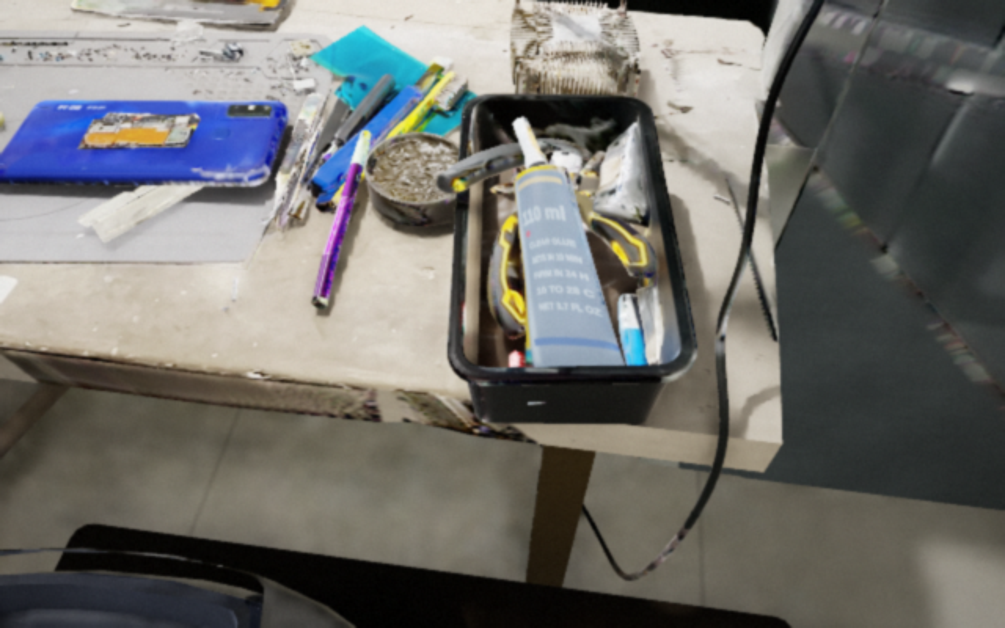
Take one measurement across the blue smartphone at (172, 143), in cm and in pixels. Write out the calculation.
True size ≈ 16.5 cm
Edge pixels: (8, 143), (281, 143)
Size in the image = 281 − 8 = 273 px
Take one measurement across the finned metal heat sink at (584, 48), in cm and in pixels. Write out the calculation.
True size ≈ 8.4 cm
Edge pixels: (510, 48), (639, 48)
Size in the image = 639 − 510 = 129 px
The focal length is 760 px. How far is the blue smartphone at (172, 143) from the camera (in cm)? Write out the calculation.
Distance = focal length × true size / size in the image = 760 × 16.5 / 273 = 45.9 cm
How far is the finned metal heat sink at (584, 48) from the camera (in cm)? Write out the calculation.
Distance = focal length × true size / size in the image = 760 × 8.4 / 129 = 49.5 cm
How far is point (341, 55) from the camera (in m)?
0.538
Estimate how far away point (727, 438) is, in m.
0.355
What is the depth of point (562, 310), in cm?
35.4
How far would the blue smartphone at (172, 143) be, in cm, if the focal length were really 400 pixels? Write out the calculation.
Distance = focal length × true size / size in the image = 400 × 16.5 / 273 = 24.2 cm
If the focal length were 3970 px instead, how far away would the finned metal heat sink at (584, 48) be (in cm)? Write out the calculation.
Distance = focal length × true size / size in the image = 3970 × 8.4 / 129 = 258.5 cm
